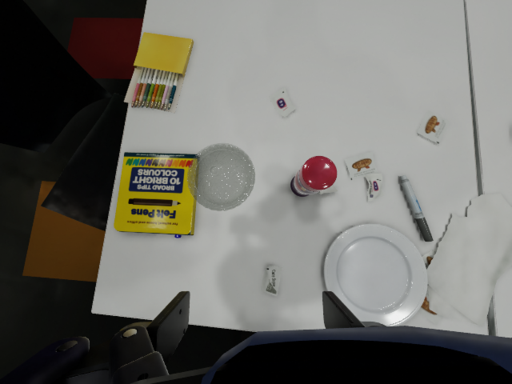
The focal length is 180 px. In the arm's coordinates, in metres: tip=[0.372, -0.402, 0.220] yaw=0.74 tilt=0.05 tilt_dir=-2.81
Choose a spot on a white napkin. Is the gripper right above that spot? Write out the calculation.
White napkin: pixel (458, 278)
Spot straight below the gripper: (261, 242)
Gap right in the image: about 0.372 m
Gap up in the image: about -0.062 m
Image right, in the arm's axes = (cos(yaw), sin(yaw)) = (cos(0.74), sin(0.74)) = (0.738, 0.674)
Image up, in the arm's axes = (-sin(yaw), cos(yaw)) = (-0.674, 0.738)
Move = gap right * image right + gap up * image up = 0.372 * (0.738, 0.674) + (-0.062) * (-0.674, 0.738) = (0.316, 0.205) m
Target = tip + move = (0.372, -0.402) + (0.316, 0.205) = (0.688, -0.197) m
Distance to move = sqrt(0.316^2 + 0.205^2) = 0.377 m
Lined up (within 0.02 m)? 0.377 >= 0.02, so no
